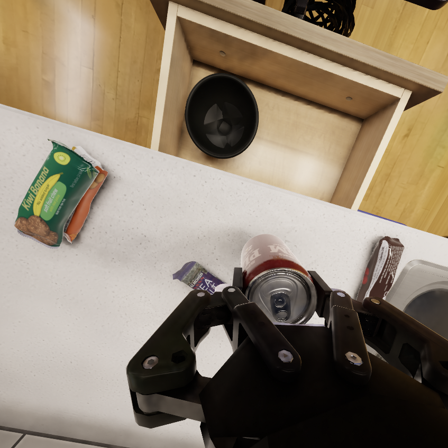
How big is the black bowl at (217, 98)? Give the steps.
Actual span ~ 12.2 cm
Opposite edges: (185, 115), (258, 115)
Span in pixels = 258 - 185 = 73 px
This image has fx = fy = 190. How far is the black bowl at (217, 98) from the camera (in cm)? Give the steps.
Depth = focal length * actual span / span in pixels = 190 * 12.2 / 73 = 31.8 cm
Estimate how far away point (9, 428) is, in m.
0.41
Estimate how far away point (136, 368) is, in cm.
6.5
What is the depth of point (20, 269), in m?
0.30
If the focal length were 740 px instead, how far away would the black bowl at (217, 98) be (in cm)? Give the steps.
Depth = focal length * actual span / span in pixels = 740 * 12.2 / 73 = 123.7 cm
